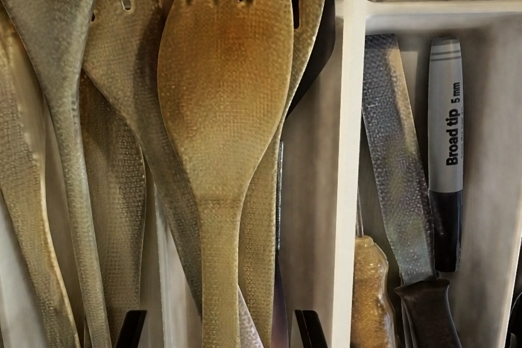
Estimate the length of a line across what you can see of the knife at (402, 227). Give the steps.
Real size ≈ 2.7 cm
Edge pixels: (385, 232), (432, 221)
Size in pixels = √((432 - 385)² + (232 - 221)²) = 48 px
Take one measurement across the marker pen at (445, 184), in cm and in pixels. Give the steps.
Real size ≈ 13.8 cm
Edge pixels: (445, 36), (445, 272)
Size in pixels = 272 - 36 = 236 px
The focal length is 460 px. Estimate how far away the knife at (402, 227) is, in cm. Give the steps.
Distance = focal length × real size / size in pixels = 460 × 2.7 / 48 = 25.9 cm
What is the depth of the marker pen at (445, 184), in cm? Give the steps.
Distance = focal length × real size / size in pixels = 460 × 13.8 / 236 = 26.9 cm
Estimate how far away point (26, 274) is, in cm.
27.8
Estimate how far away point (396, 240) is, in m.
0.272
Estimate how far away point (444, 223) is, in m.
0.276
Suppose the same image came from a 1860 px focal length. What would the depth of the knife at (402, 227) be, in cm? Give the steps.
Distance = focal length × real size / size in pixels = 1860 × 2.7 / 48 = 104.6 cm
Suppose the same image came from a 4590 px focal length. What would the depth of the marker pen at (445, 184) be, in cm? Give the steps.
Distance = focal length × real size / size in pixels = 4590 × 13.8 / 236 = 268.4 cm
